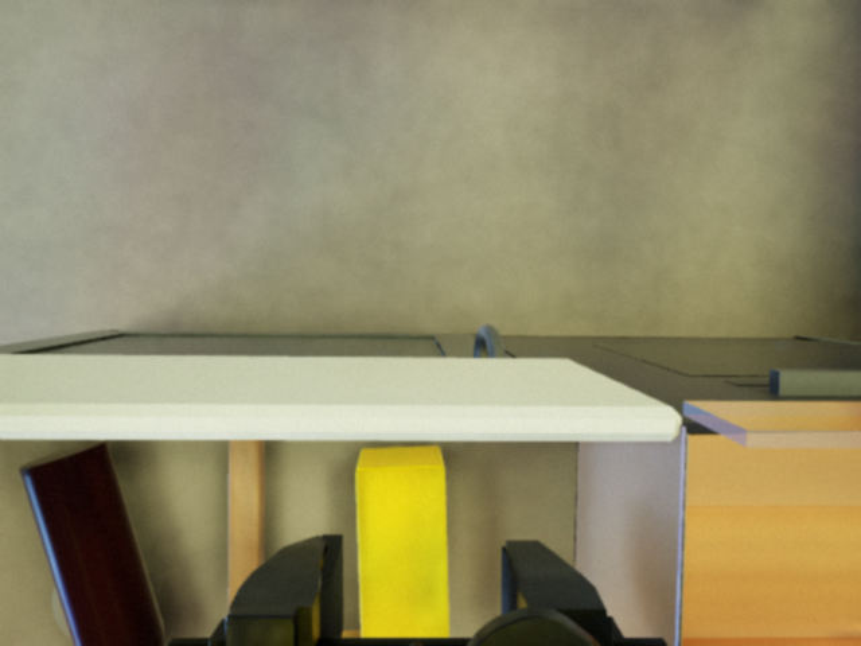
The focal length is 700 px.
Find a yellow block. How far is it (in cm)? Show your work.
Pixel: (413, 534)
Opposite edges: (358, 544), (446, 541)
Size in pixels = √((446 − 358)² + (544 − 541)²) = 88 px
Physical size ≈ 2.8 cm
Distance = focal length × physical size / size in pixels = 700 × 2.8 / 88 = 22.3 cm
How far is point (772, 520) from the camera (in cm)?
15.9
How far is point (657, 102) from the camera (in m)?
0.690
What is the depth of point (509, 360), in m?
0.254
